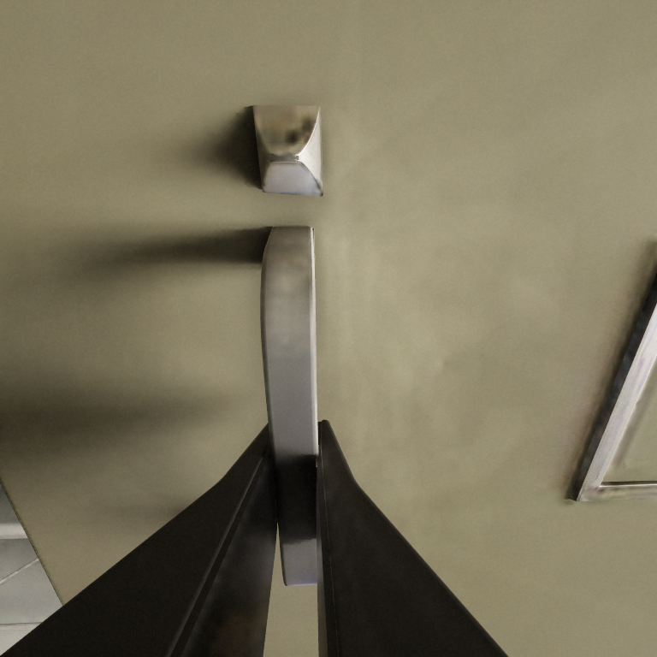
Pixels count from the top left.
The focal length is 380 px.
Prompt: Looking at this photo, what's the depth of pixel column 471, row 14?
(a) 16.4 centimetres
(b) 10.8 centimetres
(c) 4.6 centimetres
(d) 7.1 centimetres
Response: d

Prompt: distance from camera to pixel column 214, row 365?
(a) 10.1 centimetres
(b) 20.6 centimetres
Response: a

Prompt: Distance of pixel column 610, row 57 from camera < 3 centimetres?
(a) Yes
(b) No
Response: b

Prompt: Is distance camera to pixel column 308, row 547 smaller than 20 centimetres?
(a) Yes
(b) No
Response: a

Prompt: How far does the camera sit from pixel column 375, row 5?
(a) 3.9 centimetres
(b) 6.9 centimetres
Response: b

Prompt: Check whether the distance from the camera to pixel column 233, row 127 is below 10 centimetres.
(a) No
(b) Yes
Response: b

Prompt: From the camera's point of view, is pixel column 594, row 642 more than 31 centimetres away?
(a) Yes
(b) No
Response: b

